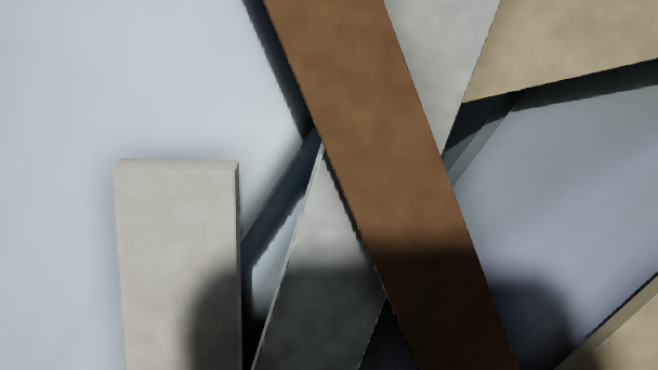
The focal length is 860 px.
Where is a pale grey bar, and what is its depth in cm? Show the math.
Position in the image: (176, 356)
Edges: (122, 332), (241, 330)
Span in the image = √((241 - 122)² + (332 - 330)²) = 119 px
Real span ≈ 1.2 cm
Depth = focal length × real span / span in the image = 860 × 1.2 / 119 = 8.7 cm
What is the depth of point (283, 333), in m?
0.089
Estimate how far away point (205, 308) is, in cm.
8.7
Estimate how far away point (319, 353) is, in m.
0.090
